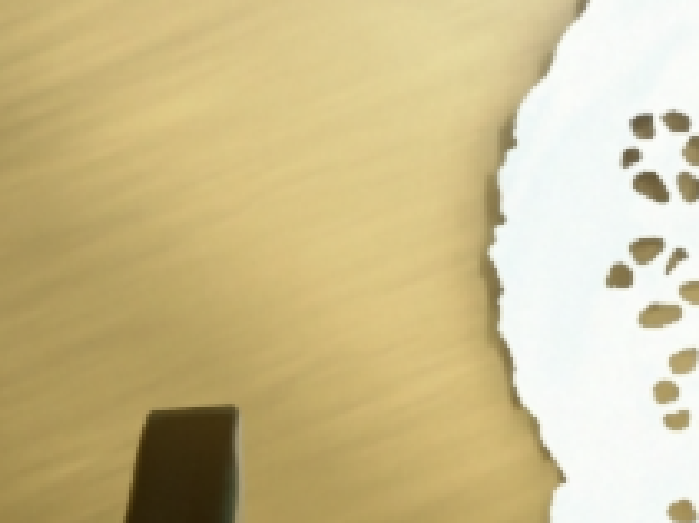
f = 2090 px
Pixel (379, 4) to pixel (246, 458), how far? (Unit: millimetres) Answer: 61
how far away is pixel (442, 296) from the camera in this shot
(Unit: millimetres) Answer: 272
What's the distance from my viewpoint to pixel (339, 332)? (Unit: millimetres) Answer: 272
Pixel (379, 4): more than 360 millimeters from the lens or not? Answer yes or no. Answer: No
